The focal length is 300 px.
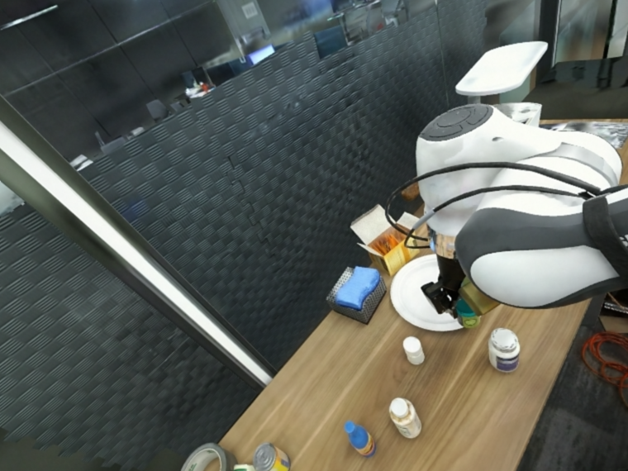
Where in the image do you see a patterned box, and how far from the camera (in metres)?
[380, 288], 0.742 metres

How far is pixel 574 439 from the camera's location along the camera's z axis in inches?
48.06

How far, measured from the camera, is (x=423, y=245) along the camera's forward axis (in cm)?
84.4

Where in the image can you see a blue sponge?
[353, 298]

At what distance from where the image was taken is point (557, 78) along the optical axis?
1416mm

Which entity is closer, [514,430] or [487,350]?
[514,430]

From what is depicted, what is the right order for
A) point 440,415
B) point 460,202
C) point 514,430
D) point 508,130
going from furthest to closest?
1. point 440,415
2. point 514,430
3. point 460,202
4. point 508,130

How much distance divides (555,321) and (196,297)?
685 mm

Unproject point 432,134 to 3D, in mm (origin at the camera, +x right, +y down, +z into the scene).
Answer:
(120, -102, 306)

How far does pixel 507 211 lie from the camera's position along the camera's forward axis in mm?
237

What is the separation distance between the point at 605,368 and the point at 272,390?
5.093ft

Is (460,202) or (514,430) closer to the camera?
(460,202)

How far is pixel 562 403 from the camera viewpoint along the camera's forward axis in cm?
131.3

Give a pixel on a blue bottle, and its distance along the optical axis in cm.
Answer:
[363,445], 50.2 cm

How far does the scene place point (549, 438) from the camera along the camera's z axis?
1.250 metres

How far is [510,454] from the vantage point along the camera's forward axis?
472mm

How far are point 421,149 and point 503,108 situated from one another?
81.2 cm

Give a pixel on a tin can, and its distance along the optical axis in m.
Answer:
[268, 453], 0.542 m

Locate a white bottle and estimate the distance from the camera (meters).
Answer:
(409,425), 0.494 meters

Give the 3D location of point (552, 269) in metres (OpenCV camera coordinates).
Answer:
(0.170, 0.025, 0.215)

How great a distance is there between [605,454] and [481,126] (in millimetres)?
1610

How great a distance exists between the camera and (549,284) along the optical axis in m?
0.223
